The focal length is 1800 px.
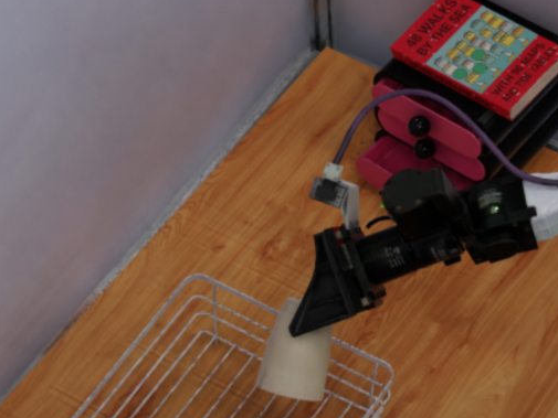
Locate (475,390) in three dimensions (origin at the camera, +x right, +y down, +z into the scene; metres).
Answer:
(0.253, 0.234, 2.310)

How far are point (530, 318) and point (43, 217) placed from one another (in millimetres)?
653

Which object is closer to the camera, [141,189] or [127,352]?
[127,352]

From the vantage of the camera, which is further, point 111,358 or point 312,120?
point 312,120

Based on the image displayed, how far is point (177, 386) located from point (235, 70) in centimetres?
49.8

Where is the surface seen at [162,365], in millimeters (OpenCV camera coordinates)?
(-153, 206, 2362)

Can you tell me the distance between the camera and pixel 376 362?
2.213 m

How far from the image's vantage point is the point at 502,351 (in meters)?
2.346

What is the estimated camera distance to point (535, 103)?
7.935 ft

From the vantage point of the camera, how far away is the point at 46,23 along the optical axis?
210.1 centimetres

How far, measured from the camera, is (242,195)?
8.322 ft

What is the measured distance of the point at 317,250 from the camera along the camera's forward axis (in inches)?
77.74

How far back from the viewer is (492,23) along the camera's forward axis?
2.428m

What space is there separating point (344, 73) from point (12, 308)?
0.662 meters

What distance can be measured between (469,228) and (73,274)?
677 mm

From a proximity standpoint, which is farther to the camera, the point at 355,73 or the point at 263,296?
the point at 355,73

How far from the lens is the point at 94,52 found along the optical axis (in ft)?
7.283

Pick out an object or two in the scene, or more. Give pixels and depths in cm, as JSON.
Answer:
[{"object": "white dish rack", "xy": [238, 295], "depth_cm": 228.6}, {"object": "beige cup", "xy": [285, 353], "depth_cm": 201.1}, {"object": "red book", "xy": [507, 75], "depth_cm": 237.0}]
